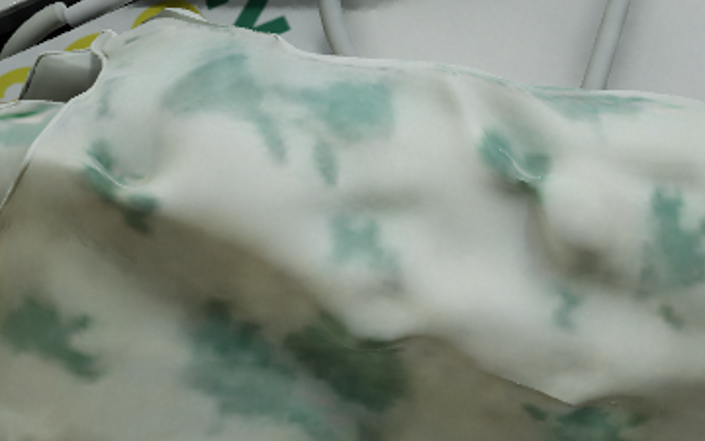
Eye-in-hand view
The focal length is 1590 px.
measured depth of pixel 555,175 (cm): 17
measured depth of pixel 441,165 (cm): 18
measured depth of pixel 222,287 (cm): 18
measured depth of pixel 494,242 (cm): 18
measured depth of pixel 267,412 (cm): 18
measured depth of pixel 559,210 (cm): 17
